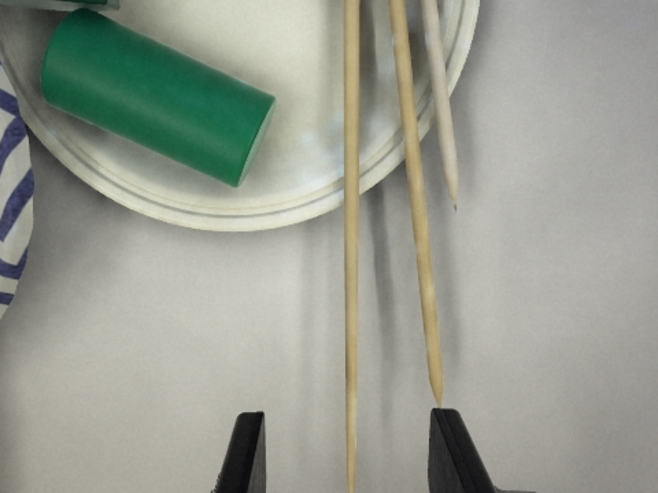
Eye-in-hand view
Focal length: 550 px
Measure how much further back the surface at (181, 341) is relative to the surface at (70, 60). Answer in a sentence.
My estimate is 5.2 cm.

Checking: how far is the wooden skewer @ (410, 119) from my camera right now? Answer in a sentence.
The depth is 15.9 cm.

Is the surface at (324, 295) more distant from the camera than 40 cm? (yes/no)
No

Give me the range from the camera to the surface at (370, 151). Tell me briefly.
Roughly 16.7 cm from the viewpoint.

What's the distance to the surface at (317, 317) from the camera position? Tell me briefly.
Maybe 19.2 cm.

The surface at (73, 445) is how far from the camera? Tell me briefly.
Looks like 20.2 cm.

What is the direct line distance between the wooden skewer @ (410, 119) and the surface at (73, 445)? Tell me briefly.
Best guess: 16.7 cm.

